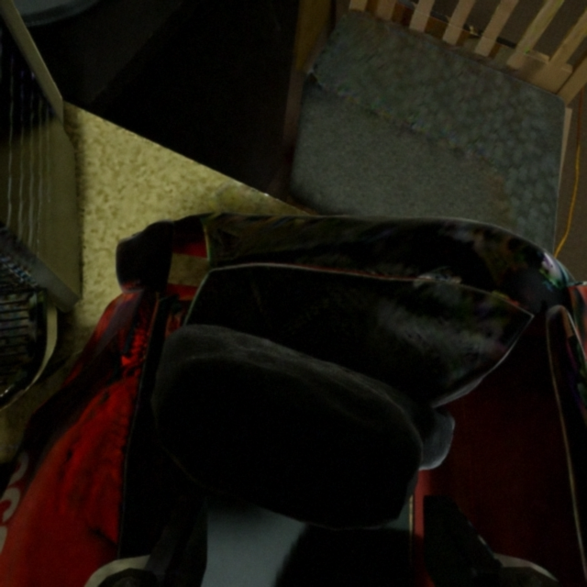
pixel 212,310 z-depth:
25.7 cm
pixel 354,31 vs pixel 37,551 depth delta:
55.4 cm
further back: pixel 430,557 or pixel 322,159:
pixel 322,159
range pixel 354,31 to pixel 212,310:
72.7 cm
